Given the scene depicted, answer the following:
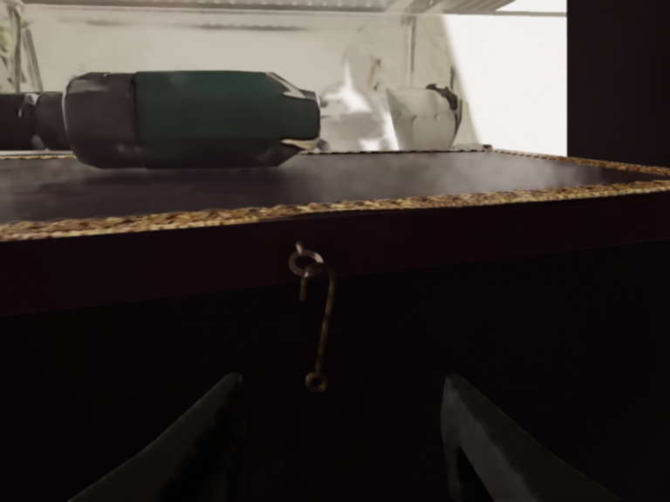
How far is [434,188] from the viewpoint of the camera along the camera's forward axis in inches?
9.81

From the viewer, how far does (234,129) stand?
0.321m

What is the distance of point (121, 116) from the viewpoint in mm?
311

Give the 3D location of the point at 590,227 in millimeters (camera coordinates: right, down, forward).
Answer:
(118, -11, 224)

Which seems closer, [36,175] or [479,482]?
[479,482]

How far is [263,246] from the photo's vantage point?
17.5 centimetres

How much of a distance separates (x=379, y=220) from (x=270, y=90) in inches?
6.85

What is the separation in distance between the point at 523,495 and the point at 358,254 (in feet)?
0.421

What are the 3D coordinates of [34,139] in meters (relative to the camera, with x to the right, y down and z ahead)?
(-0.201, -0.075, 0.324)

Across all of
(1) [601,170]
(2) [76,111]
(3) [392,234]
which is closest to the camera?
(3) [392,234]

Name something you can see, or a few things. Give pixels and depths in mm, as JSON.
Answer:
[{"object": "thin metal hook", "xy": [318, 367], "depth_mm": 178}, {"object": "power drill", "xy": [263, 136], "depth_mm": 326}]

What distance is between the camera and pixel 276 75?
330 mm

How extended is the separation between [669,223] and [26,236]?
0.908 feet

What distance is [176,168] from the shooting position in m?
0.337

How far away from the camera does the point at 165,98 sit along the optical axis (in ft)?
1.021

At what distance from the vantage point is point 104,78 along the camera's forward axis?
312 millimetres

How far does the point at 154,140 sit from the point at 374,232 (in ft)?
0.643

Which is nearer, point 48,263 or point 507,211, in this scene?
point 48,263
